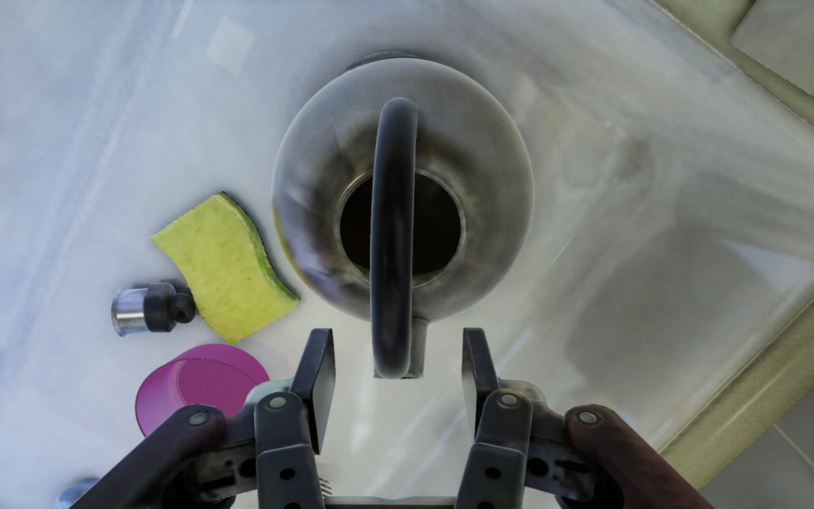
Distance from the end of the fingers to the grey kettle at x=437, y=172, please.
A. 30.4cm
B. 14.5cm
B
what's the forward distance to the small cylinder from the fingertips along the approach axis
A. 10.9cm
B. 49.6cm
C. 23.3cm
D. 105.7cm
C
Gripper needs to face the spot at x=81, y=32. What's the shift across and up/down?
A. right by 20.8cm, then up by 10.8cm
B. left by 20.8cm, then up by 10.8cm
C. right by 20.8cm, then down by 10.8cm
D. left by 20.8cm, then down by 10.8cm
B
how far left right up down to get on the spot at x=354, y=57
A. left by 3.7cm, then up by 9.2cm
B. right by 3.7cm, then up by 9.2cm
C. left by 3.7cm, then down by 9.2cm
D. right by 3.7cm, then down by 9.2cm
A
